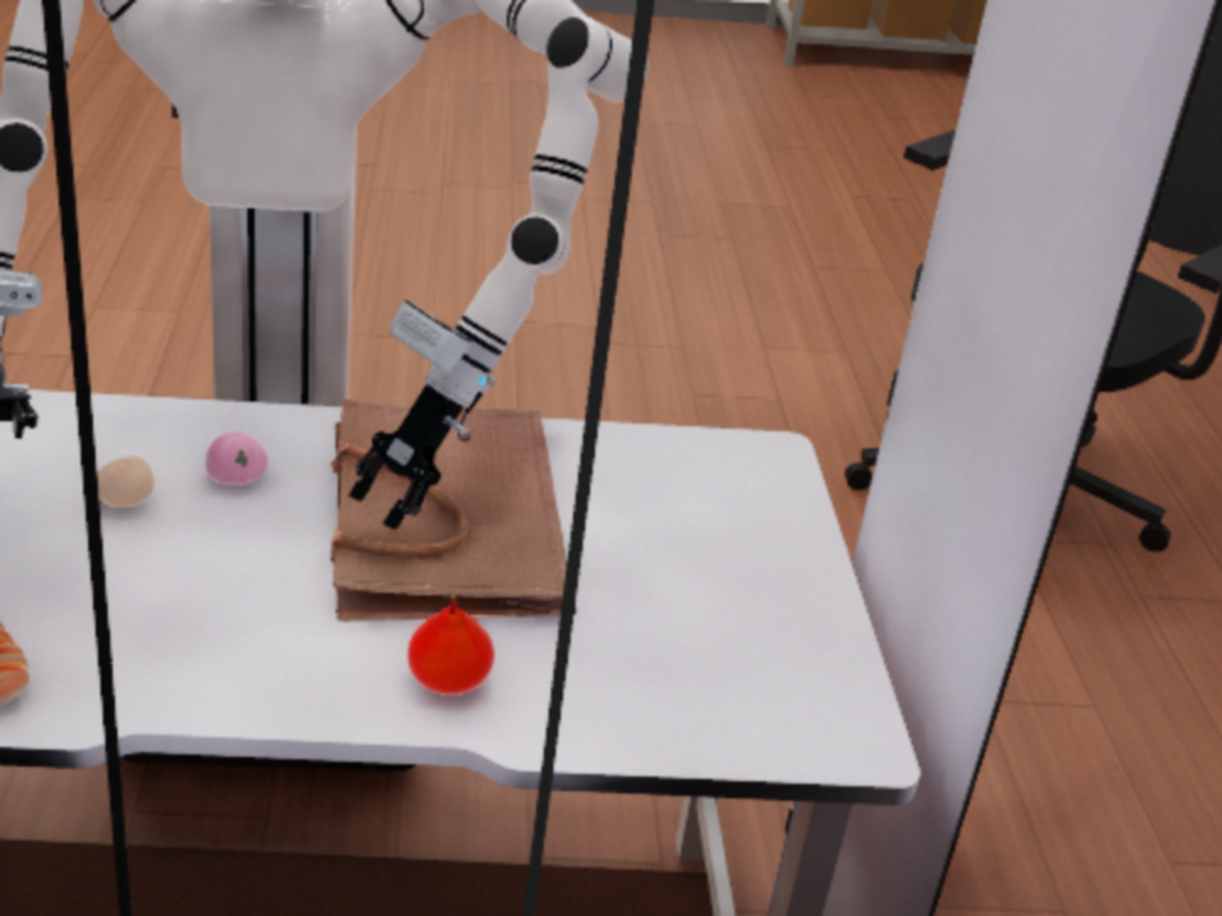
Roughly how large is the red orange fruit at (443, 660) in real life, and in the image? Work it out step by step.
Actual size: about 8.4 cm
Edges: (419, 683), (482, 624)
Apparent size = sqrt((482 - 419)^2 + (683 - 624)^2) = 86 px
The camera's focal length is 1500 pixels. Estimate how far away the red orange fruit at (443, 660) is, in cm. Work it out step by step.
Distance = focal length * actual size / apparent size = 1500 * 8.4 / 86 = 146.5 cm
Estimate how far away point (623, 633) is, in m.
1.599
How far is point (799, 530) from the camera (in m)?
1.777
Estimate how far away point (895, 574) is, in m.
1.675
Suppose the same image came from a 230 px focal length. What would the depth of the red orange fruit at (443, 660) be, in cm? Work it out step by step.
Distance = focal length * actual size / apparent size = 230 * 8.4 / 86 = 22.5 cm
